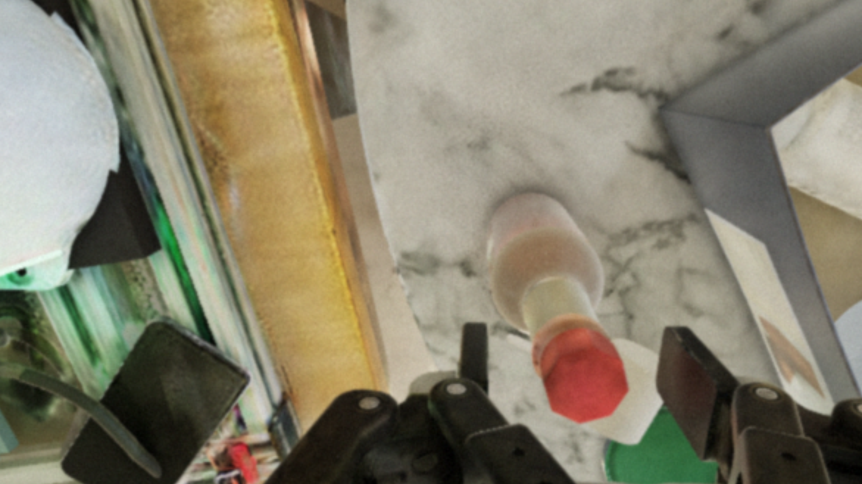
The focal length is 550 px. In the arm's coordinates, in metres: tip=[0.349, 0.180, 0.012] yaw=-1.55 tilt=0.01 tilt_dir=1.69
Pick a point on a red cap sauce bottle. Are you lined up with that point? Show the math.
Red cap sauce bottle: at (543, 292)
Spot straight below the gripper: (541, 270)
Offset right in the picture: about -0.004 m
Offset up in the picture: about 0.005 m (as if seen from straight overhead; perspective puts the point's pixel below the landing spot)
Picture right, in the arm's axes = (cos(yaw), sin(yaw)) = (cos(-1.55), sin(-1.55)) = (0.021, -1.000)
Picture up, in the arm's axes = (-sin(yaw), cos(yaw)) = (1.000, 0.021)
Move = offset right * picture right + offset up * picture up = -0.004 * (0.021, -1.000) + 0.005 * (1.000, 0.021) = (0.005, 0.004) m
Target = tip + move = (0.349, 0.180) + (0.005, 0.004) = (0.354, 0.184) m
Length of the move = sqrt(0.005^2 + 0.004^2) = 0.006 m
Lined up (within 0.02 m)? 0.006 < 0.02, so yes
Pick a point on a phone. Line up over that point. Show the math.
Phone: at (159, 405)
Spot straight below the gripper: (541, 270)
Offset right in the picture: about -0.231 m
Offset up in the picture: about -0.119 m
Picture right, in the arm's axes = (cos(yaw), sin(yaw)) = (cos(-1.55), sin(-1.55)) = (0.021, -1.000)
Picture up, in the arm's axes = (-sin(yaw), cos(yaw)) = (1.000, 0.021)
Move = offset right * picture right + offset up * picture up = -0.231 * (0.021, -1.000) + (-0.119) * (1.000, 0.021) = (-0.124, 0.229) m
Target = tip + move = (0.349, 0.180) + (-0.124, 0.229) = (0.225, 0.409) m
Length of the move = sqrt((-0.124)^2 + 0.229^2) = 0.260 m
Lined up to begin with (within 0.02 m)? 0.260 >= 0.02, so no
